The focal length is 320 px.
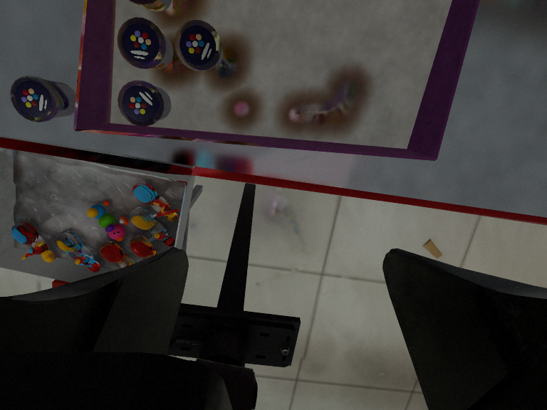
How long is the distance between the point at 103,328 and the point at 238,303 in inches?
18.12

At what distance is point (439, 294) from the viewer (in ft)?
0.307

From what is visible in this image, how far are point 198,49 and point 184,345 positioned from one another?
1.279ft

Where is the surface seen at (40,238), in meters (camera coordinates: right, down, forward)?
(-0.474, 0.069, 0.649)

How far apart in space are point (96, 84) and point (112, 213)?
14.16 inches

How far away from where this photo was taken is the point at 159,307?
11.0 cm

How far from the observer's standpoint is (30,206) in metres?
0.641

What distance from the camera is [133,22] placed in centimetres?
32.1

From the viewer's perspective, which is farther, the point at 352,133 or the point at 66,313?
the point at 352,133

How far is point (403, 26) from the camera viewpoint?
0.373 m

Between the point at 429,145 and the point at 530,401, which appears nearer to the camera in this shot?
the point at 530,401

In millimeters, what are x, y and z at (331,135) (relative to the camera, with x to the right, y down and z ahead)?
(75, -89, 410)

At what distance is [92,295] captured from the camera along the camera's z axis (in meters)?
0.075

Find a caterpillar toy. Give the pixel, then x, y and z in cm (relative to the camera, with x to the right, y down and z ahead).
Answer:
(107, 221), at (-32.7, 3.2, 62.7)

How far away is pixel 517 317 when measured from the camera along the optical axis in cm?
6.7

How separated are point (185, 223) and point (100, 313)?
610 mm

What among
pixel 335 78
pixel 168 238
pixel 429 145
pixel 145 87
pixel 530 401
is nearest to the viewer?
pixel 530 401

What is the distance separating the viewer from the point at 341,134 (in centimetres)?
41.0
